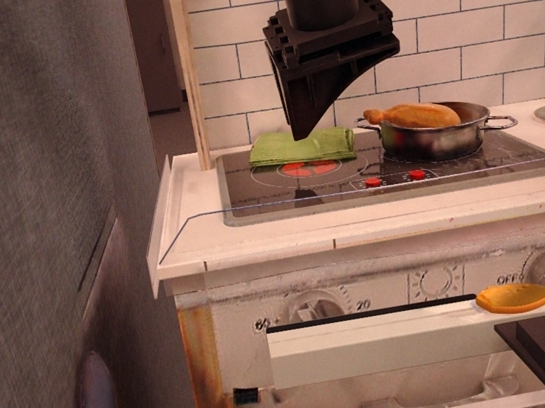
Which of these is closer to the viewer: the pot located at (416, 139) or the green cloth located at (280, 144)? the pot
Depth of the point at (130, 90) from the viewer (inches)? around 40.0 inches
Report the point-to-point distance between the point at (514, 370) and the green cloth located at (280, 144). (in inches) around 11.6 inches
